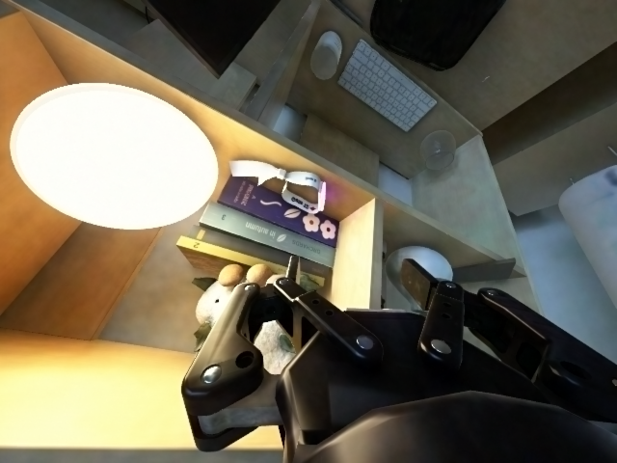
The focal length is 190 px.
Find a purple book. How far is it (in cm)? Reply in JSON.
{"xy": [248, 196], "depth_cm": 27.6}
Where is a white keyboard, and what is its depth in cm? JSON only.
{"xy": [373, 70], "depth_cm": 50.8}
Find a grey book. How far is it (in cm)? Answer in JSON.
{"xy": [216, 216], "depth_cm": 25.4}
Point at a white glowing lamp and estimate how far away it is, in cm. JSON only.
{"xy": [85, 129], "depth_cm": 15.0}
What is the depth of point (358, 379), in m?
0.059
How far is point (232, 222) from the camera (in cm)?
26.1
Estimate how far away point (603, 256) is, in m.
0.525
